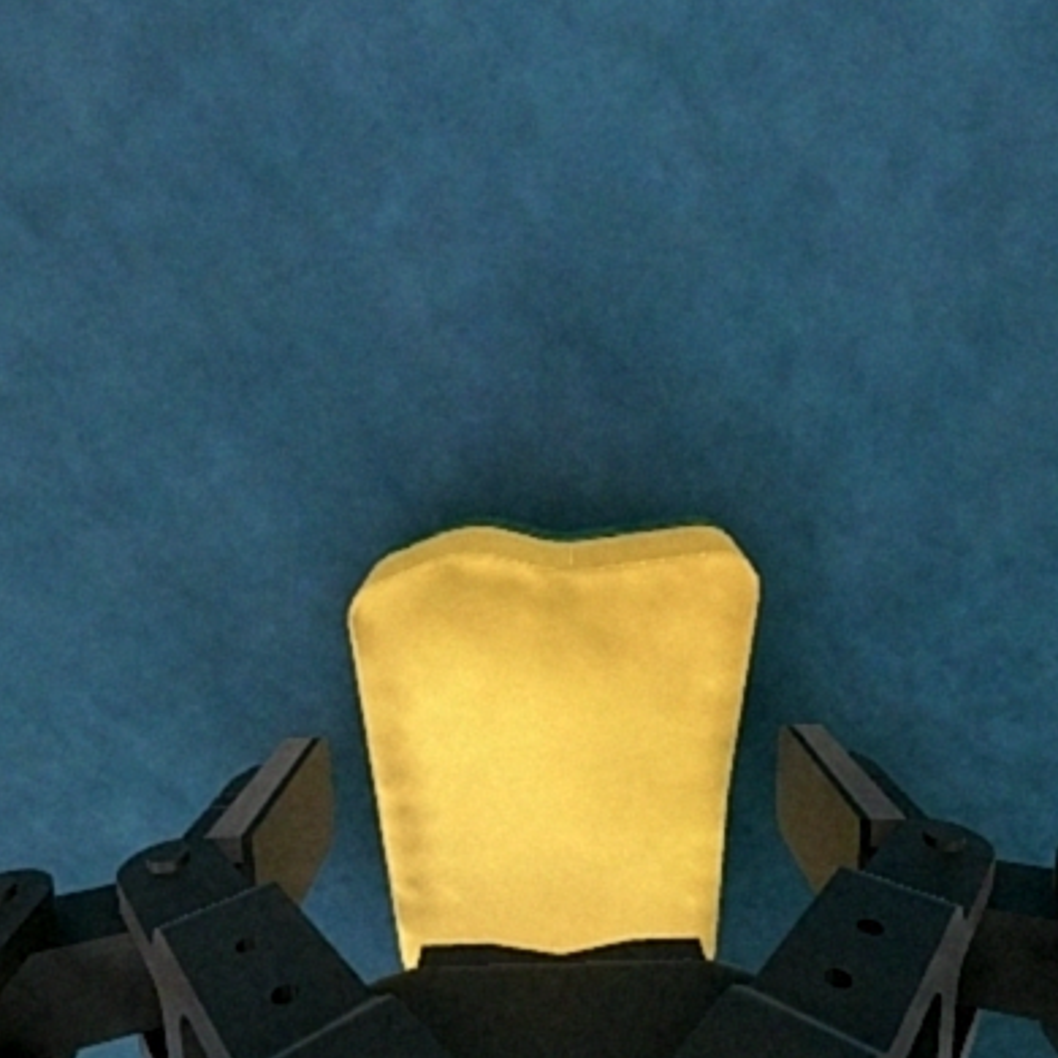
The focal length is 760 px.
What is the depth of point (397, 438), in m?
0.153
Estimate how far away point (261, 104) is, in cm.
13.4
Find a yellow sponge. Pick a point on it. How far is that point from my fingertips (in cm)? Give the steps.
Where the fingertips would meet: pixel (554, 766), depth ≈ 15.0 cm
Yellow sponge: pixel (573, 682), depth ≈ 14.2 cm
Forward = object depth - fingertip depth = 14.2 - 15.0 = -0.8 cm
Right of the fingertips ≈ 0.4 cm
Down from the fingertips ≈ -1.8 cm
Distance = √(forward² + right² + down²) = √((-0.8)² + 0.4² + (-1.8)²) = 2.0 cm
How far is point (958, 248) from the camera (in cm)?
14.3
